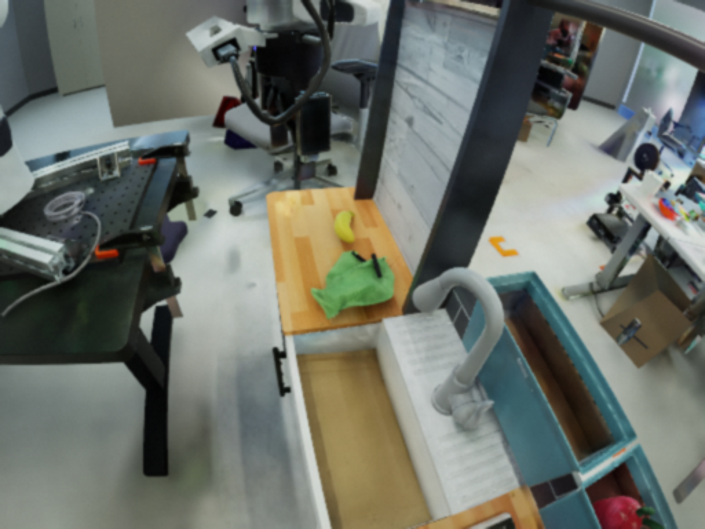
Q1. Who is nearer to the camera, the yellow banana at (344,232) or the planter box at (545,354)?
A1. planter box

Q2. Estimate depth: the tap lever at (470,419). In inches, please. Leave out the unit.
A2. 15.7

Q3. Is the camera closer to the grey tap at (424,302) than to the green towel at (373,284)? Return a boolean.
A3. True

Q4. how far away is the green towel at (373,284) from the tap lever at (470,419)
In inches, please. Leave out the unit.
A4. 10.8

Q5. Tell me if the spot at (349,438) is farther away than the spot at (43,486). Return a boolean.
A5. False

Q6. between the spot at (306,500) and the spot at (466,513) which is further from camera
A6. spot at (306,500)

